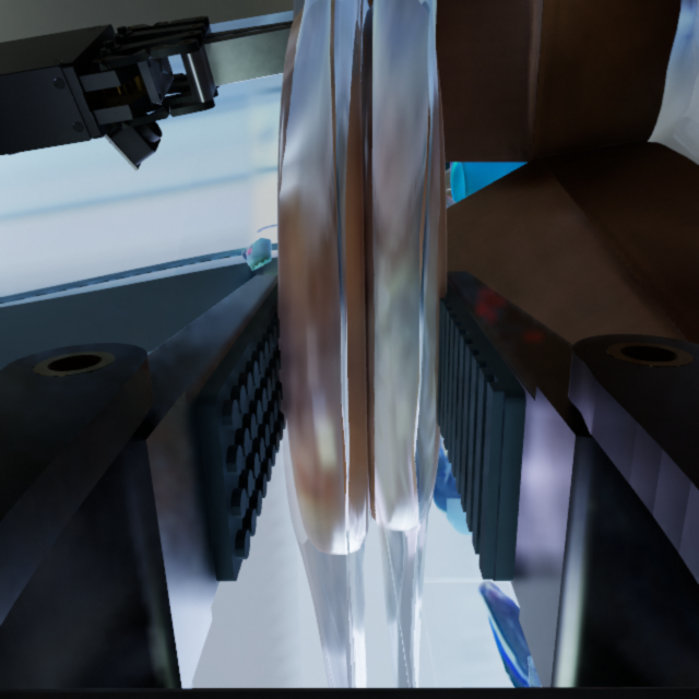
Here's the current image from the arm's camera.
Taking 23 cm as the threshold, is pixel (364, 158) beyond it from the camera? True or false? false
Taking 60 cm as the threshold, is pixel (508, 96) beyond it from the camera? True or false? false
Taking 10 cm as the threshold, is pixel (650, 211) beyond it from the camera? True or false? true
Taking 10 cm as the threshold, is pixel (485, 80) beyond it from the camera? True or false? true
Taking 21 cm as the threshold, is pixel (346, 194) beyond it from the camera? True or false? false
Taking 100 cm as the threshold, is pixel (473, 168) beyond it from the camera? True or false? false
